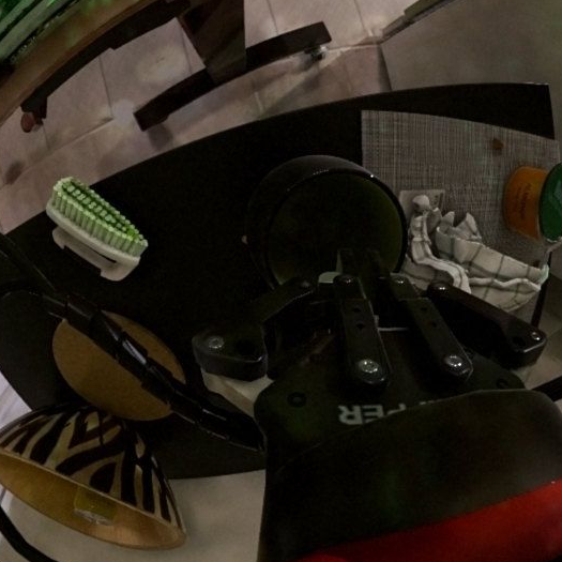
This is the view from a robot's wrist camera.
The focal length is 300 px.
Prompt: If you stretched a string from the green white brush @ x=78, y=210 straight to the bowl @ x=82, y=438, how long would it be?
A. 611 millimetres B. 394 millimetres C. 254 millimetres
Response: C.

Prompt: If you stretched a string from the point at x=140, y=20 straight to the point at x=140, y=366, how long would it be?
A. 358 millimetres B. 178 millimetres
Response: A.

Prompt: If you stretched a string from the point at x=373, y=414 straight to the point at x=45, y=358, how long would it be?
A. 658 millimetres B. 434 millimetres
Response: B.

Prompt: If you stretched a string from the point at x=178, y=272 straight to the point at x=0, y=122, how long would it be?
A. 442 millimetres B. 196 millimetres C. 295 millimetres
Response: C.

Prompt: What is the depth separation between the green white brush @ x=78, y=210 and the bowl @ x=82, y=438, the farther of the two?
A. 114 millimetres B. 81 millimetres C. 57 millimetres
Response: C.

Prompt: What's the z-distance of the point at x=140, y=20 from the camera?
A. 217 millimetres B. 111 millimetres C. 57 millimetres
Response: A.

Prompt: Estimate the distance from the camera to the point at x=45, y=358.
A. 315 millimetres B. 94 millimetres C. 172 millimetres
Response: A.

